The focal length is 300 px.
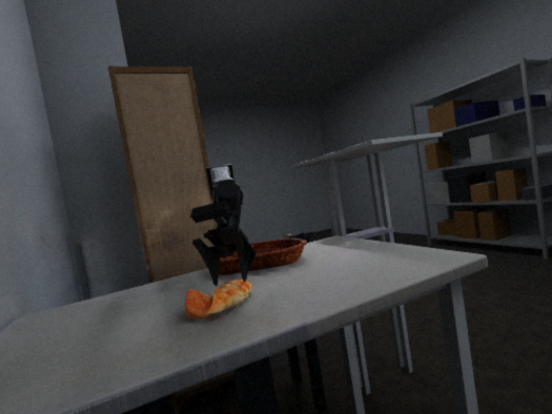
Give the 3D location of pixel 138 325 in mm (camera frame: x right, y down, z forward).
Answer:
(-308, 264, 658)

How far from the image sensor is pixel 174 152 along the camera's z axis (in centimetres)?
151.0

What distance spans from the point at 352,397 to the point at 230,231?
3.536ft

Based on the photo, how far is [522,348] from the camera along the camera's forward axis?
162.0 centimetres

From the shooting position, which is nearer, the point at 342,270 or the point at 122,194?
the point at 342,270

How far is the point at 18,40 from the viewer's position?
1326mm

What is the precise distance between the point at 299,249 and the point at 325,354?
3.808ft

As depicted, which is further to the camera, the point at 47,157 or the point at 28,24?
the point at 28,24

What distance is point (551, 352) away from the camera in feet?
5.095

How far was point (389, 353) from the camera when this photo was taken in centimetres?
174.6

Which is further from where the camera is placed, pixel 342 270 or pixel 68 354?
pixel 342 270

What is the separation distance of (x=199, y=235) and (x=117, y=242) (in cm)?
53.6

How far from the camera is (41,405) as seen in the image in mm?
415

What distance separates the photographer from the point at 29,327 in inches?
29.83

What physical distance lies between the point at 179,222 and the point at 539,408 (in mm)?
1749

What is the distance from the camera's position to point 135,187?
1.432 metres

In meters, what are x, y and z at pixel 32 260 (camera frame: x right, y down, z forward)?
(-0.871, 0.189, 1.041)

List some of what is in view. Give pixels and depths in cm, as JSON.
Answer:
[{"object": "golden braided bread", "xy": [239, 290], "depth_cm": 69.2}, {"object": "round orange bread roll", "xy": [198, 308], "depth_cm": 63.9}]
